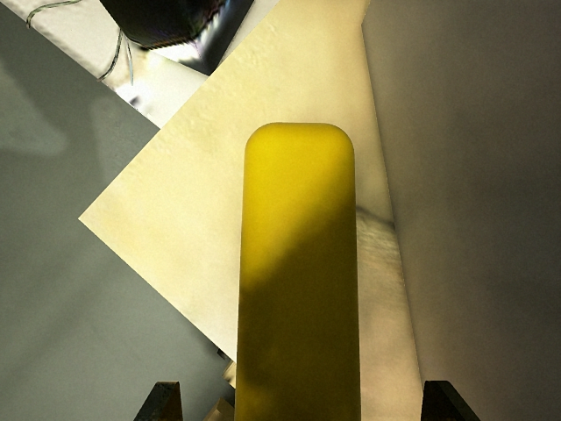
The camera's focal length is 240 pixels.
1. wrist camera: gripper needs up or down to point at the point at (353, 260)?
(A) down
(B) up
(B)
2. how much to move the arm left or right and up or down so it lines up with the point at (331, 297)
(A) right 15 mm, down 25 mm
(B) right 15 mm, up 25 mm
(B)
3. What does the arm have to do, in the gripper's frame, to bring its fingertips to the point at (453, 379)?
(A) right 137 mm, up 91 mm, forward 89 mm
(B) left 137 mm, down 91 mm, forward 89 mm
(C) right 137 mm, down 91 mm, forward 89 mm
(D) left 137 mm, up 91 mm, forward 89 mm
(C)
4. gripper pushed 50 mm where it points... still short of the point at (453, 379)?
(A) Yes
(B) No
(A)
